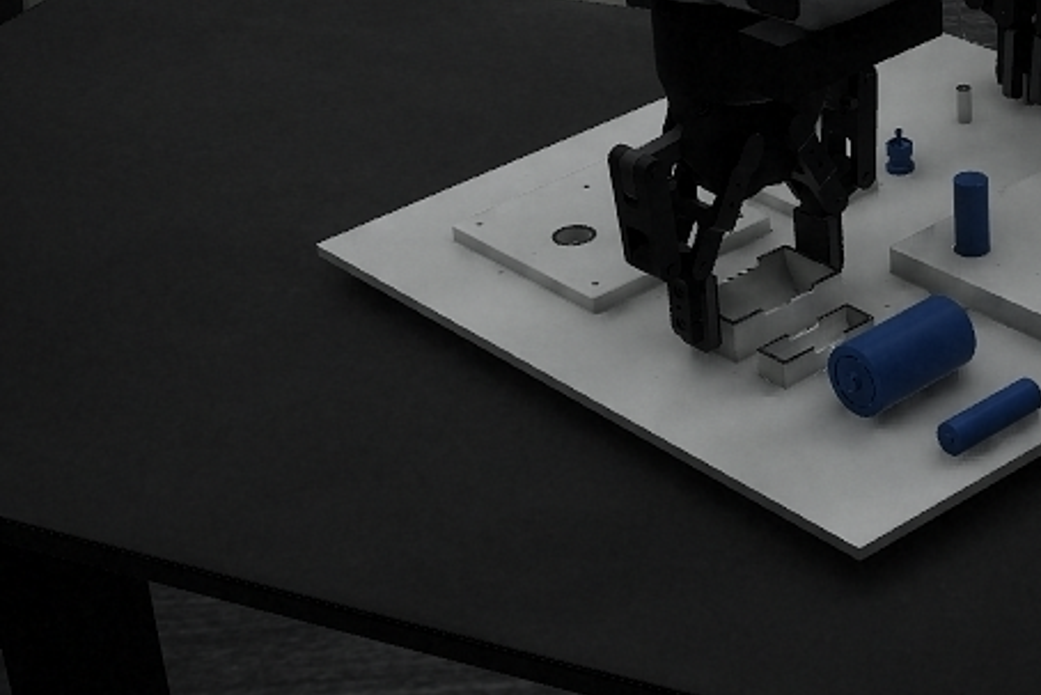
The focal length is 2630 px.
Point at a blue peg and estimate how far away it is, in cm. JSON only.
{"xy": [968, 182], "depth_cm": 119.1}
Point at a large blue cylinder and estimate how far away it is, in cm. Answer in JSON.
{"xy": [922, 340], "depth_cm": 111.1}
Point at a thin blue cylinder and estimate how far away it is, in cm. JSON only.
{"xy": [966, 430], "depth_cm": 107.6}
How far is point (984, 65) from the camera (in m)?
1.427
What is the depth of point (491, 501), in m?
1.111
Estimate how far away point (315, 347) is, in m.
1.241
